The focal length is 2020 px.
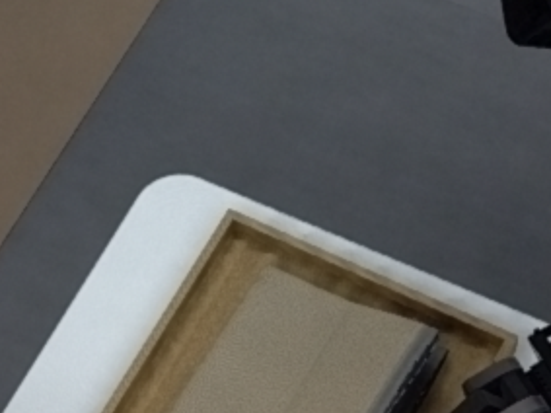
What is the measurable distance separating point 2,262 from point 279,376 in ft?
3.46

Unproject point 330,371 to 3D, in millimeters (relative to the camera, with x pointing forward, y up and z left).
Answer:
(1562, -127, -42)

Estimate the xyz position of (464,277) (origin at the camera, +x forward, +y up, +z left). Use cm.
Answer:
(253.6, -8.9, -23.7)

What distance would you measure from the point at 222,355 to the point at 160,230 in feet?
0.46

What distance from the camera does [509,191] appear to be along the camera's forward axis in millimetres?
2596

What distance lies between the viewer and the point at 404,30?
8.949ft

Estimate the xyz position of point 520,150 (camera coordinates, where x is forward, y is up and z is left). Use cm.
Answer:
(262.6, 7.2, -31.8)

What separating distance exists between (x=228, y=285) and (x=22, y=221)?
996mm

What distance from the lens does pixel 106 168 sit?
8.637ft

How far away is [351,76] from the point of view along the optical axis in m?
2.69

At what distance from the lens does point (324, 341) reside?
1.58 m

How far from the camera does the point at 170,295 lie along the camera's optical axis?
165.0 cm

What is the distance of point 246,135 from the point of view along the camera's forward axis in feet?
8.70

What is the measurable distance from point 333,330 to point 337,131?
1080 millimetres

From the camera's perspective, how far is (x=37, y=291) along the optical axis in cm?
254.5

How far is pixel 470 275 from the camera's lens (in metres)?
2.54
